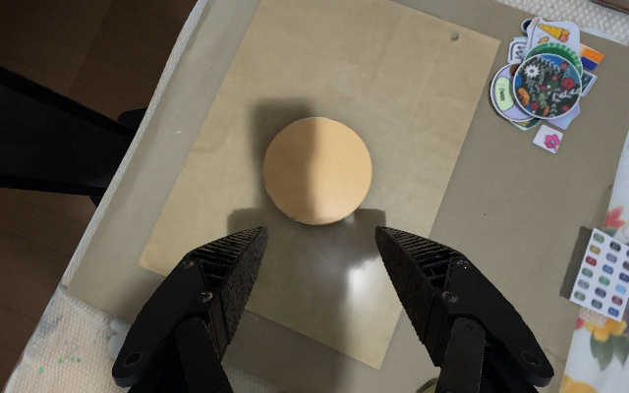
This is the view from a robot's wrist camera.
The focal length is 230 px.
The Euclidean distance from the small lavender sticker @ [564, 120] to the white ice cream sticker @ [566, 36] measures 81 millimeters.
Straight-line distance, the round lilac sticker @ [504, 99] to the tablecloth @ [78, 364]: 454 millimeters.
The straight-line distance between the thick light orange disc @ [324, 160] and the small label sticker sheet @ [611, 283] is 270 millimeters.
